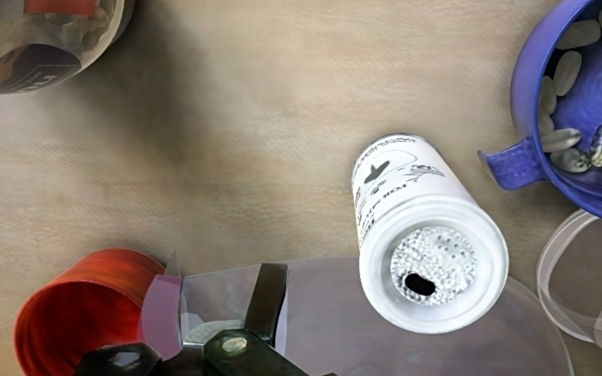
1. How far off is the small white patterned shaker near x=404, y=196 from the spot at x=125, y=240?
Options: 66.9 centimetres | 27.6 centimetres | 43.0 centimetres | 17.7 centimetres
17.7 centimetres
2. Check the photo: how much farther is the spot at x=182, y=67 than the small white patterned shaker near x=404, y=196?
Options: 18.5 centimetres | 9.2 centimetres
9.2 centimetres
3. How much distance lies between the spot at x=182, y=67 and the spot at x=121, y=30, point to point?
Options: 5.7 centimetres | 3.3 centimetres
3.3 centimetres
4. The spot at x=415, y=155 is how far from the camera?
Options: 43.9 centimetres | 25.0 centimetres | 135.5 centimetres | 77.2 centimetres
25.0 centimetres
5. How far back from the lens is the spot at x=12, y=340?
Options: 61.1 centimetres | 33.9 centimetres | 110.0 centimetres | 18.8 centimetres
33.9 centimetres
6. Pick the farther one: the spot at x=199, y=137 or the spot at x=219, y=339.
Options: the spot at x=199, y=137 | the spot at x=219, y=339
the spot at x=199, y=137
7. How far off is the spot at x=125, y=240 from whoever took this picture?
Options: 69.2 centimetres | 31.8 centimetres | 14.6 centimetres
31.8 centimetres
